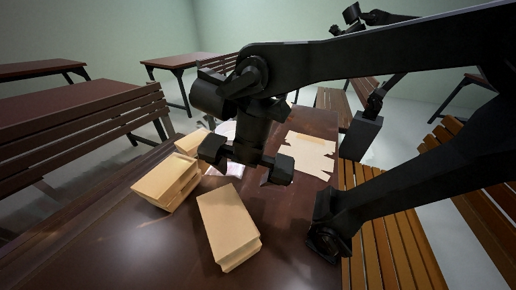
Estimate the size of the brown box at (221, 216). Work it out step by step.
Actual size ~ 13.1 cm
Opposite edges: (209, 192), (239, 252)
Size in the image = sqrt((239 - 209)**2 + (252 - 192)**2) = 67 px
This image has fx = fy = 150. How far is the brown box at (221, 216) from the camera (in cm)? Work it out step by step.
Distance = focal length * actual size / size in the image = 150 * 13.1 / 67 = 29.3 cm
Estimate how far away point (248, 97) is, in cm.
21.9
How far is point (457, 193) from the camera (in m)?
0.15
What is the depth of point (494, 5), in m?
0.09
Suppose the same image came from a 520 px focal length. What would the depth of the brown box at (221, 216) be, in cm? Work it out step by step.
Distance = focal length * actual size / size in the image = 520 * 13.1 / 67 = 101.7 cm
